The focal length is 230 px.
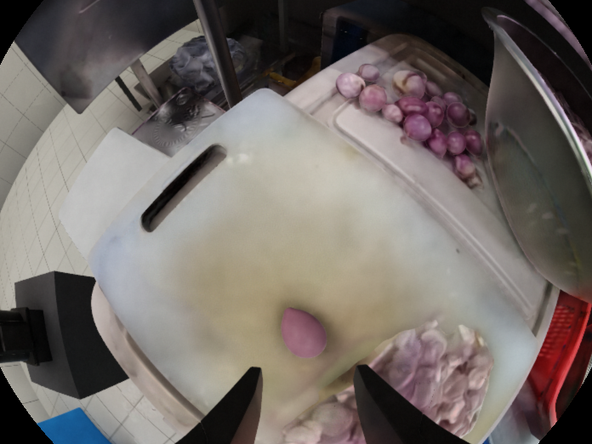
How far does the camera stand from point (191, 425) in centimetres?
11.2

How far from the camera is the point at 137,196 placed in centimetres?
14.6

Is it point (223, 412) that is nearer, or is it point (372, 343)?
point (223, 412)

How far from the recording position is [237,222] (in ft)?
0.466

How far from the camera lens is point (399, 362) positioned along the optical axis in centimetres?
11.2

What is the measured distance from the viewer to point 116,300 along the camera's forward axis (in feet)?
0.410

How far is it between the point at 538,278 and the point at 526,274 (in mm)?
31

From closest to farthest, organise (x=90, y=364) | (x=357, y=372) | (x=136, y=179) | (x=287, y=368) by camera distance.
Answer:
(x=357, y=372)
(x=287, y=368)
(x=90, y=364)
(x=136, y=179)

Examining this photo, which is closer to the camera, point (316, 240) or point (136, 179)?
point (316, 240)

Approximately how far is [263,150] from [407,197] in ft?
0.354

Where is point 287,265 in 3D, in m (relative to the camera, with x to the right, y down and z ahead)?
(-0.005, 0.026, 0.135)

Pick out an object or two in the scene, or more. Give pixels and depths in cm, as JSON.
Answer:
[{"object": "white cutting board", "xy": [192, 319], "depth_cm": 12.5}, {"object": "whole shallot", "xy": [416, 132], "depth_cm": 16.1}, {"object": "purple shallot", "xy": [310, 342], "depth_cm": 10.4}, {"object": "large steel bowl", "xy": [548, 156], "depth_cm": 6.4}]

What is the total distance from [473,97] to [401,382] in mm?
321

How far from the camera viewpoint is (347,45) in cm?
42.6

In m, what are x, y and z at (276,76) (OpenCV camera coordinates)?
(-0.088, -0.664, 0.896)

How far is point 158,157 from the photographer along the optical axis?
0.397 m

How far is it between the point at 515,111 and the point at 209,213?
0.212m

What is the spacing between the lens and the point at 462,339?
117 millimetres
